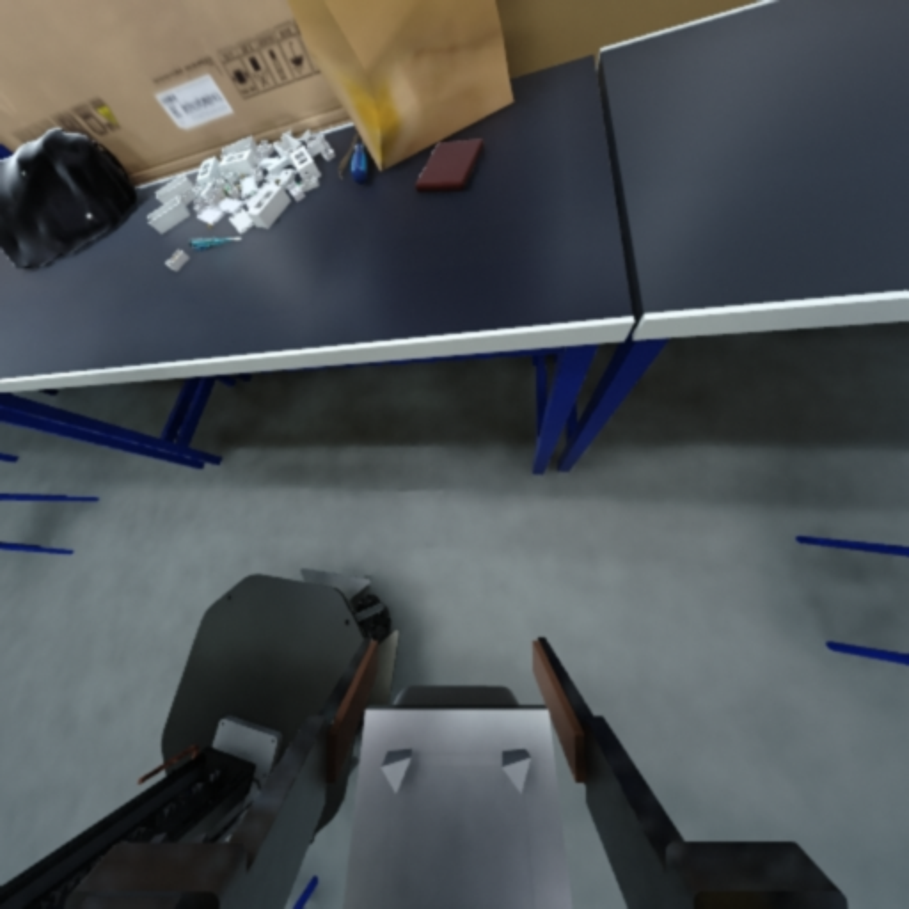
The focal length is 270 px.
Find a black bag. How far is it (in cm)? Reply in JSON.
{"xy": [73, 189], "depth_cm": 61.6}
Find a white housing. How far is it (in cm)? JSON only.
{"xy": [263, 205], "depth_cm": 49.5}
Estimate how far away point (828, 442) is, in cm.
84.6
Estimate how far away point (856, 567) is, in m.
0.743
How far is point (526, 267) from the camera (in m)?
0.348
